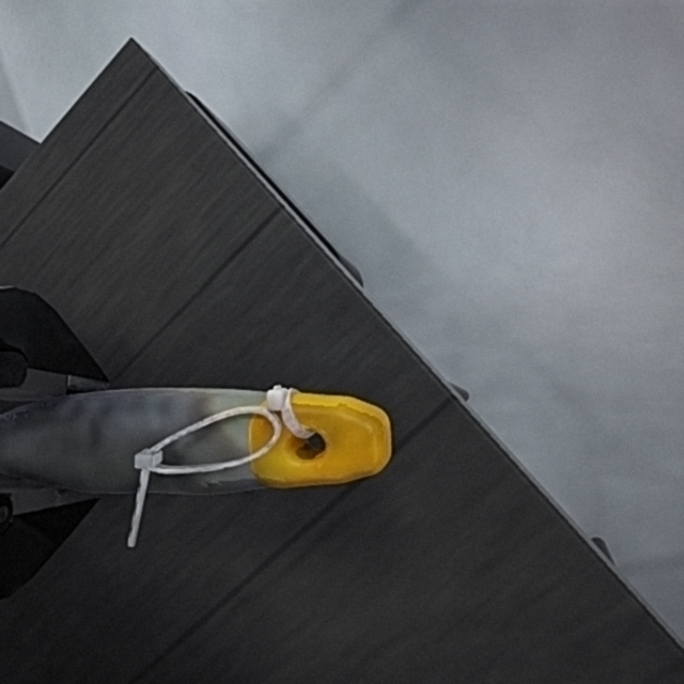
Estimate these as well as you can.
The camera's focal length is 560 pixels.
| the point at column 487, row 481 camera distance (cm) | 14.4 |
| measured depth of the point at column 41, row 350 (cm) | 13.0 |
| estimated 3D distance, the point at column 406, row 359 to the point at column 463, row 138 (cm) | 101.2 |
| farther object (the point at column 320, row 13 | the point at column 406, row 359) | point at column 320, row 13 |
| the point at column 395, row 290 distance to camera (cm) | 106.6 |
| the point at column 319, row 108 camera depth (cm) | 118.8 |
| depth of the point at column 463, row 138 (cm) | 106.5 |
